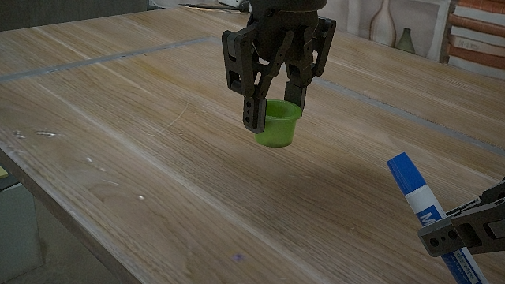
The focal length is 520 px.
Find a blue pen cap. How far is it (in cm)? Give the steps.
Location: (405, 173)
Endpoints: (396, 156), (415, 190)
Apparent size = sqrt((415 - 396)**2 + (190 - 156)**2) = 39 px
Physical size ~ 2.8 cm
Depth = focal length * physical size / apparent size = 520 * 2.8 / 39 = 37.3 cm
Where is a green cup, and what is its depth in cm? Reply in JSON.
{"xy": [278, 110], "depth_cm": 54.7}
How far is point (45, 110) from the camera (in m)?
0.657
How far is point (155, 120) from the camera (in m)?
0.655
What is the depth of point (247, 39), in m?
0.443
